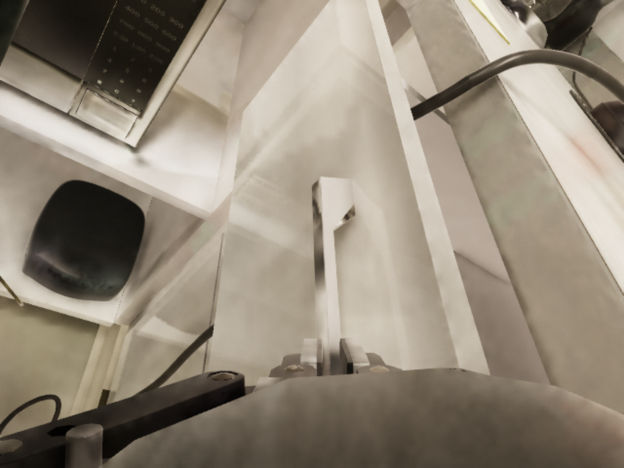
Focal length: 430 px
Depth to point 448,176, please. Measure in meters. 0.450
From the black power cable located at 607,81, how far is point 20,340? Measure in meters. 0.988
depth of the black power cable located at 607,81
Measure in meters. 0.286
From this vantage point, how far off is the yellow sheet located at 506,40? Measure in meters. 0.444
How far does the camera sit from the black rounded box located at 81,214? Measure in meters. 0.863
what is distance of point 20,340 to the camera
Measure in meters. 0.840
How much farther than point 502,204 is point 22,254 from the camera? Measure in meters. 0.602
